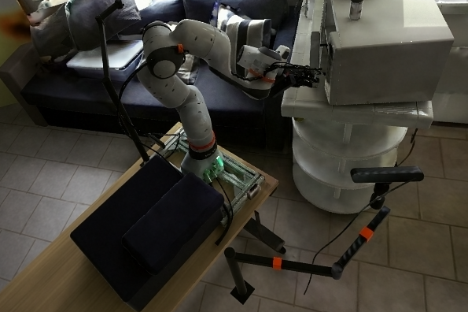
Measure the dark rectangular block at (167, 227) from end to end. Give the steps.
True size ≈ 37.4 cm
Edge pixels: (136, 259), (209, 186)
Apparent size = √((209 - 136)² + (259 - 186)²) = 103 px
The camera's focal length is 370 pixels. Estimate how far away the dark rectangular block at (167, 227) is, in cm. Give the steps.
Distance = focal length × true size / apparent size = 370 × 37.4 / 103 = 134.3 cm
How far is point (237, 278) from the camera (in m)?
1.18
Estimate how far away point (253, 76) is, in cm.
129.6
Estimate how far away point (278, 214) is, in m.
2.25
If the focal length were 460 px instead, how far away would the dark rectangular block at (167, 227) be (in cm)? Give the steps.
Distance = focal length × true size / apparent size = 460 × 37.4 / 103 = 167.0 cm
